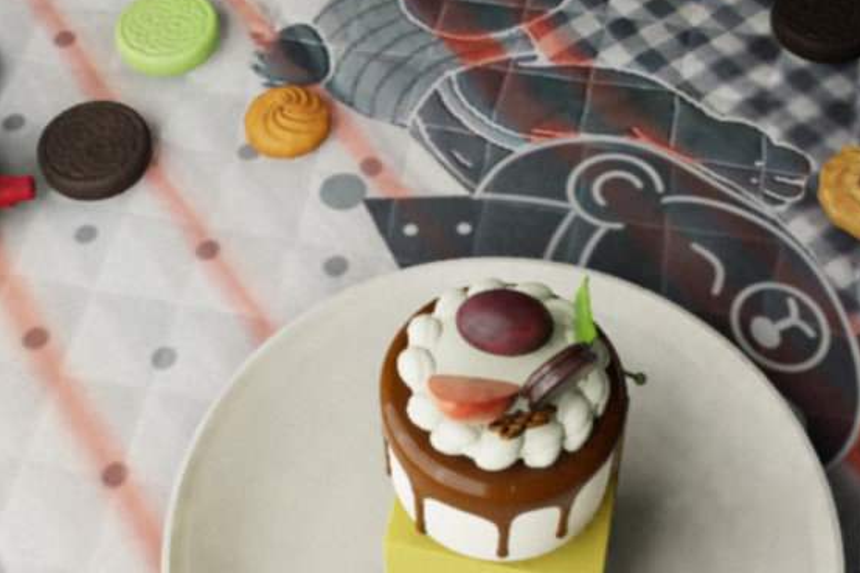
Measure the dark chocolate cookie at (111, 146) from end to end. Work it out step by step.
True span ≈ 4.3 cm
Edge pixels: (39, 165), (152, 136)
Span in pixels = sqrt((152 - 39)^2 + (165 - 136)^2) = 117 px
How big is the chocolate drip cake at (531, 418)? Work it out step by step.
True span ≈ 6.2 cm
Edge pixels: (382, 423), (626, 415)
Span in pixels = sqrt((626 - 382)^2 + (423 - 415)^2) = 244 px
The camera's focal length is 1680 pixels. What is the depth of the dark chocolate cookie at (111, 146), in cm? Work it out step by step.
Depth = focal length * true span / span in pixels = 1680 * 4.3 / 117 = 61.7 cm
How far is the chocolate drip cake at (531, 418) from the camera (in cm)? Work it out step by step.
Depth = focal length * true span / span in pixels = 1680 * 6.2 / 244 = 42.7 cm
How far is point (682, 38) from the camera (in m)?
0.653
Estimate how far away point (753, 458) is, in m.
0.511
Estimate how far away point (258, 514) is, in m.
0.518
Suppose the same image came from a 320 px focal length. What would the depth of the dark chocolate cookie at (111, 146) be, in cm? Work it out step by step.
Depth = focal length * true span / span in pixels = 320 * 4.3 / 117 = 11.8 cm
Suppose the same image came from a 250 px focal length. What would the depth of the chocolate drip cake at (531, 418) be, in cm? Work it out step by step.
Depth = focal length * true span / span in pixels = 250 * 6.2 / 244 = 6.4 cm
